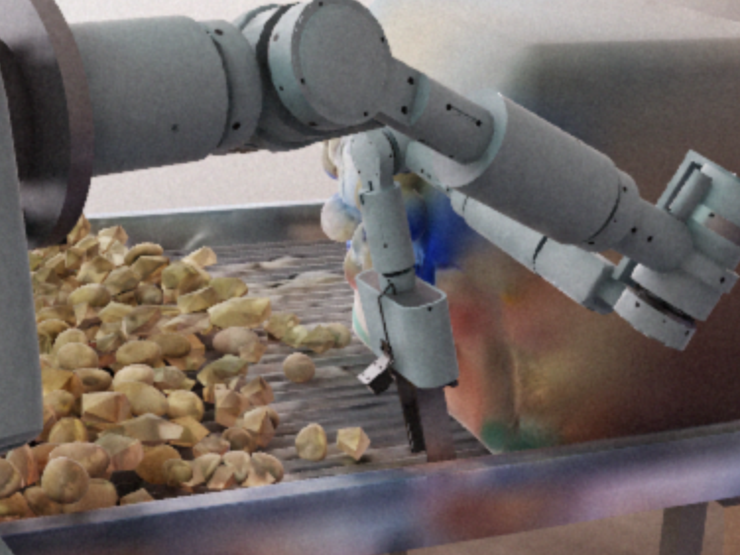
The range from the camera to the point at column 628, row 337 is 1.6 metres.
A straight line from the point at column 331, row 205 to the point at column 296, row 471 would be 0.3 metres long.
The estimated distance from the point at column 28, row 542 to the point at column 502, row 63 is 0.6 metres.
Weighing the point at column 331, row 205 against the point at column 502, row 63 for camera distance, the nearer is the point at column 502, row 63.
